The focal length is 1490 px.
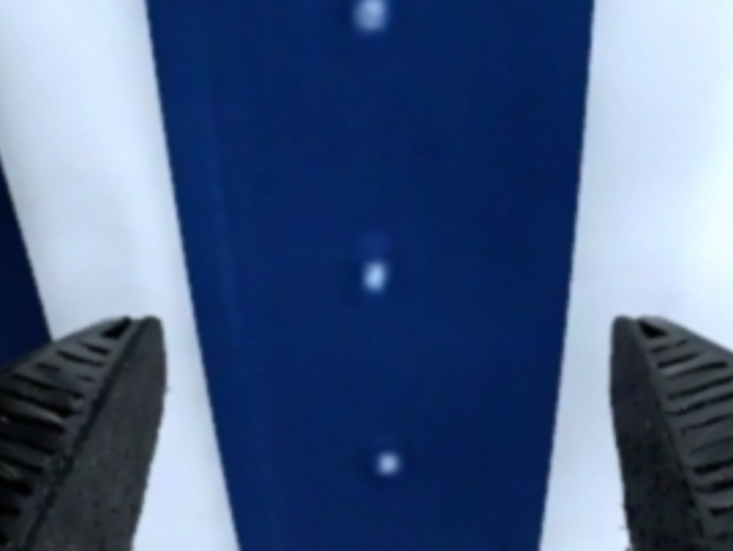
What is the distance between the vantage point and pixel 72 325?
7.50 inches

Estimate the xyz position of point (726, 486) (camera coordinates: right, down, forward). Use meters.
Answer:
(0.033, 0.019, 0.133)

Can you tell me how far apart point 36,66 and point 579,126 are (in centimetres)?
5.9

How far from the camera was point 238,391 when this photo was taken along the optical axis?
0.20 meters

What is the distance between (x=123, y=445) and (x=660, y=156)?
0.221 ft

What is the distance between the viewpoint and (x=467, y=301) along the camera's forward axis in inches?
7.12

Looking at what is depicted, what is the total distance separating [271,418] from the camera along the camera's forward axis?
0.650ft

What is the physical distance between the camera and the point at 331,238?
0.17 m

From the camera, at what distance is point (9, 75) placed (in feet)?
0.53

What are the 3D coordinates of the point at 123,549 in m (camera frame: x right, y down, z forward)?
(-0.025, 0.029, 0.157)

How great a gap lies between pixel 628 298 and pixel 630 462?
0.03 meters

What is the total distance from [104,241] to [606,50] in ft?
0.21

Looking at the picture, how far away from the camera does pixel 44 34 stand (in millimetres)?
159

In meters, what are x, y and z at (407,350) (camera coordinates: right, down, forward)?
(0.005, 0.009, 0.187)

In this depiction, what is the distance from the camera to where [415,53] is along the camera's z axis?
0.509 feet

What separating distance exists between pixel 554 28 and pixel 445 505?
0.268ft

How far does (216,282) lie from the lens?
18.1 cm
